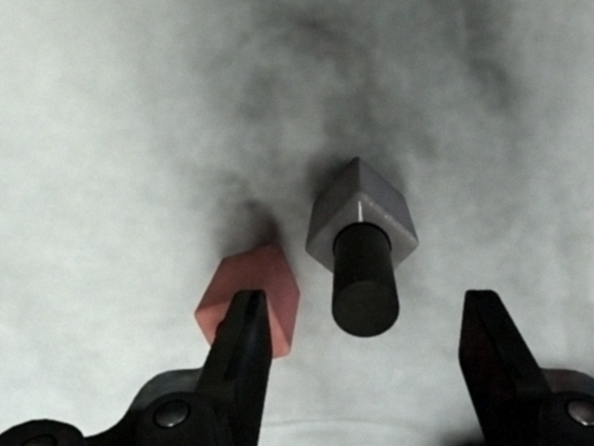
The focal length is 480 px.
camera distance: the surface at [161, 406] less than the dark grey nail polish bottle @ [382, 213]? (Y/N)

Y

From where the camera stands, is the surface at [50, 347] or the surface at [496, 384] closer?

surface at [496, 384]

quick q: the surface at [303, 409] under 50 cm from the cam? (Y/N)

Y

